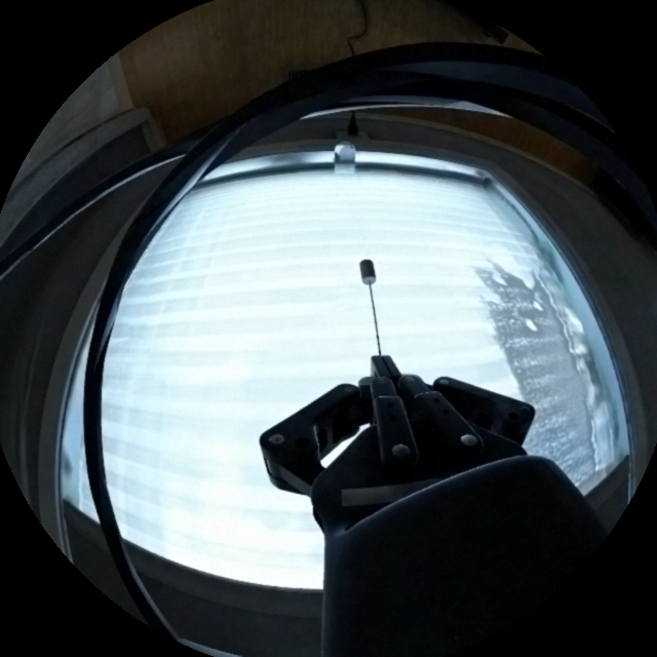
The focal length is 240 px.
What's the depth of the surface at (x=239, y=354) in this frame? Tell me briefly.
Depth: 20.5 cm.
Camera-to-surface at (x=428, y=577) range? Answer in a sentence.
It's about 2.0 cm away.
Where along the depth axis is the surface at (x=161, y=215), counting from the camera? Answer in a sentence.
Its depth is about 3.1 cm.
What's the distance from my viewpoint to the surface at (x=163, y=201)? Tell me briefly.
3.0 cm.
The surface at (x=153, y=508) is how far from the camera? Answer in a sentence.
It's 12.9 cm away.
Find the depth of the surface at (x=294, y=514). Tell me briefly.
Roughly 13.9 cm.
